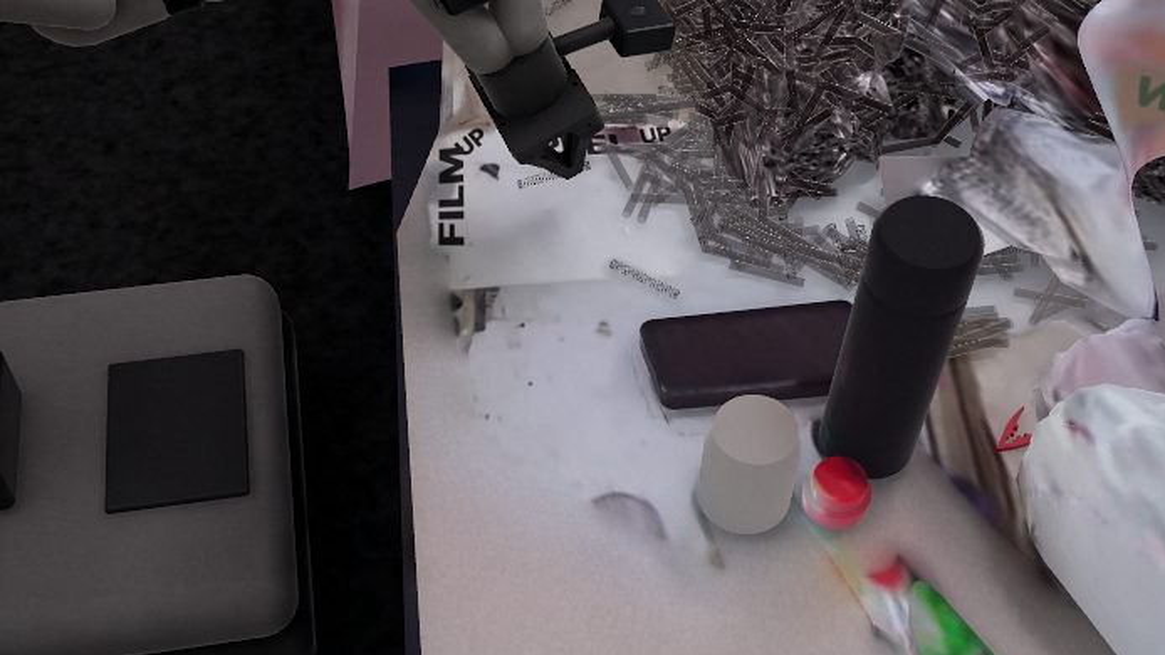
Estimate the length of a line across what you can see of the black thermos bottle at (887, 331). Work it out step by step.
Actual size ≈ 6.4 cm
Opposite edges: (849, 319), (948, 352)
Size in pixels = √((948 - 849)² + (352 - 319)²) = 104 px
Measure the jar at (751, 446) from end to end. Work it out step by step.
Actual size ≈ 9.4 cm
Opposite edges: (740, 534), (759, 395)
Size in pixels = √((759 - 740)² + (534 - 395)²) = 140 px
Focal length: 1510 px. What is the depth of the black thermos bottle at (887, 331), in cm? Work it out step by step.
Distance from the camera = focal length × actual size / size in pixels = 1510 × 6.4 / 104 = 92.9 cm
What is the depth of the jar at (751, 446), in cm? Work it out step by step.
Distance from the camera = focal length × actual size / size in pixels = 1510 × 9.4 / 140 = 101.4 cm
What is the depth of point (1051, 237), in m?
1.11
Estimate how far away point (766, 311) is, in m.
1.09
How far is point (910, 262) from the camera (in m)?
0.86
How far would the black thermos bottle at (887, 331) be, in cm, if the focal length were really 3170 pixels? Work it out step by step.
Distance from the camera = focal length × actual size / size in pixels = 3170 × 6.4 / 104 = 195.1 cm
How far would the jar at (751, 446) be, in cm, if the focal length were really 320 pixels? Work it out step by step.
Distance from the camera = focal length × actual size / size in pixels = 320 × 9.4 / 140 = 21.5 cm
